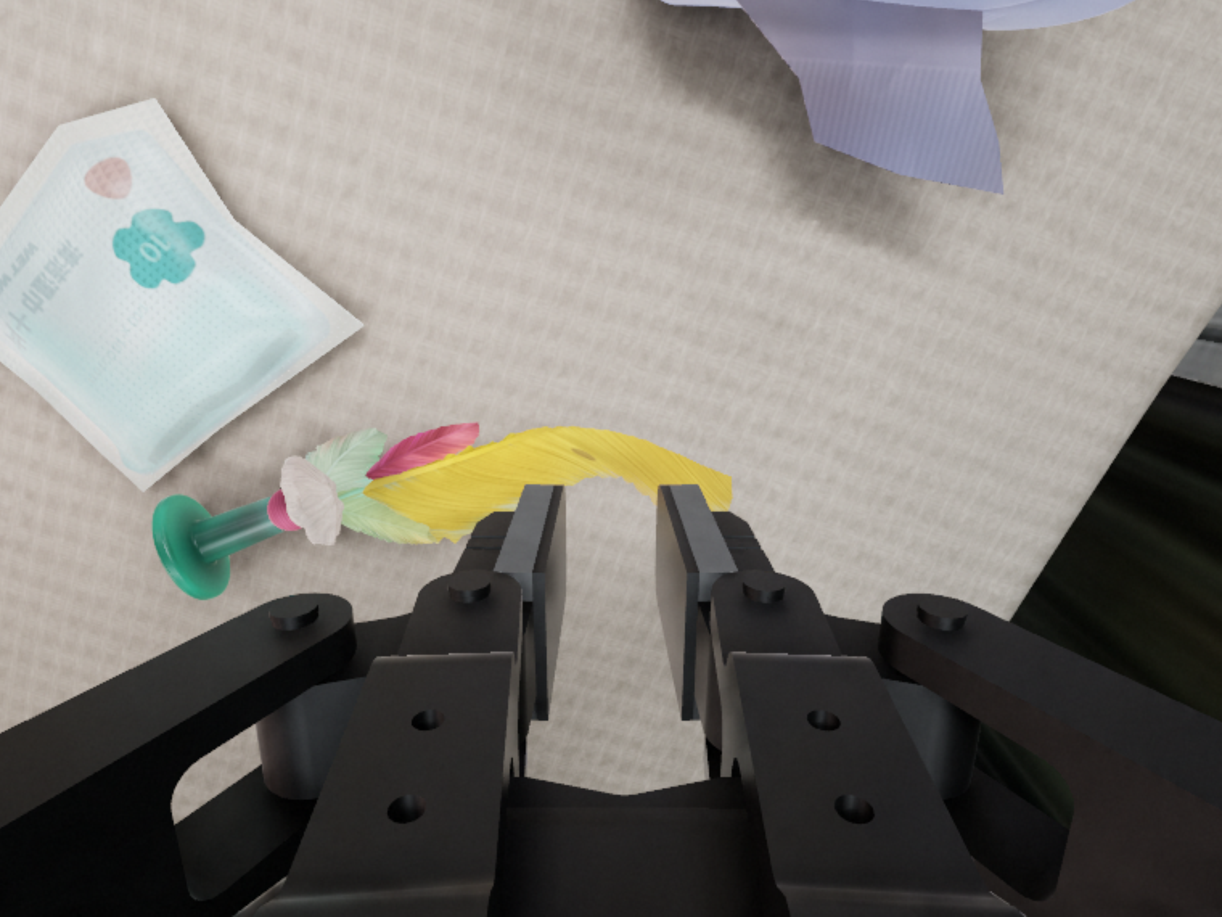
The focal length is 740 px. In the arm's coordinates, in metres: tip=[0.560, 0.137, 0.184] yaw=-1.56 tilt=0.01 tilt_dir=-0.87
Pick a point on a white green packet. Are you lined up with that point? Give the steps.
White green packet: pixel (171, 337)
Going straight down, the gripper lands at: (603, 390)
Error right in the image: about -0.135 m
Error up in the image: about 0.020 m
Image right, in the arm's axes = (cos(yaw), sin(yaw)) = (cos(-1.56), sin(-1.56)) = (0.011, -1.000)
Image up, in the arm's axes = (-sin(yaw), cos(yaw)) = (1.000, 0.011)
Move = error right * image right + error up * image up = -0.135 * (0.011, -1.000) + 0.020 * (1.000, 0.011) = (0.019, 0.135) m
New position = tip + move = (0.560, 0.137) + (0.019, 0.135) = (0.579, 0.272) m
Length of the move = sqrt(0.019^2 + 0.135^2) = 0.136 m
Lined up (within 0.02 m)? 0.136 >= 0.02, so no
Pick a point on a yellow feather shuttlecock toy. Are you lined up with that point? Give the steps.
Yellow feather shuttlecock toy: pixel (414, 501)
Going straight down, the gripper lands at: (603, 390)
Error right in the image: about -0.064 m
Error up in the image: about -0.035 m
Image right, in the arm's axes = (cos(yaw), sin(yaw)) = (cos(-1.56), sin(-1.56)) = (0.011, -1.000)
Image up, in the arm's axes = (-sin(yaw), cos(yaw)) = (1.000, 0.011)
Move = error right * image right + error up * image up = -0.064 * (0.011, -1.000) + (-0.035) * (1.000, 0.011) = (-0.036, 0.064) m
New position = tip + move = (0.560, 0.137) + (-0.036, 0.064) = (0.524, 0.201) m
Length of the move = sqrt((-0.036)^2 + 0.064^2) = 0.073 m
Lined up (within 0.02 m)? 0.073 >= 0.02, so no
